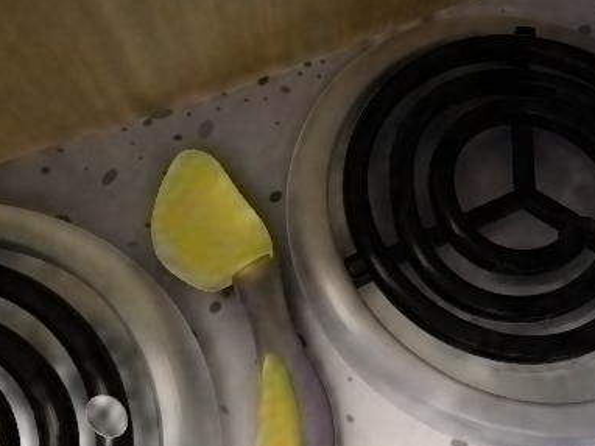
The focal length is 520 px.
Quick check: how far is the yellow utensil located at (193, 242) from the point at (558, 256), in m? Digits only. 0.096
Tell me how far it is between the point at (8, 351) and the point at (86, 226). (Unit: m) Digits only. 0.042
the depth at the yellow utensil located at (193, 242), in m? Digits only. 0.148
